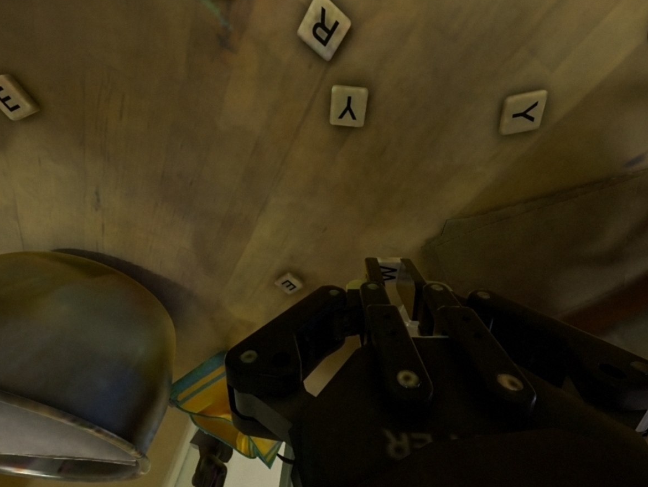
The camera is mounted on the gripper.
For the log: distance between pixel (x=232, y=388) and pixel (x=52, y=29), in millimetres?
194 mm

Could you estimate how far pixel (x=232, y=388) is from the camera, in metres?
0.087 m

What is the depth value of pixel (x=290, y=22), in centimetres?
12.5 cm

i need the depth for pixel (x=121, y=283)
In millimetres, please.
212 mm

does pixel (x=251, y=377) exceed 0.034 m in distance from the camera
Yes

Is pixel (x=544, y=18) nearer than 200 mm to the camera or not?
Yes

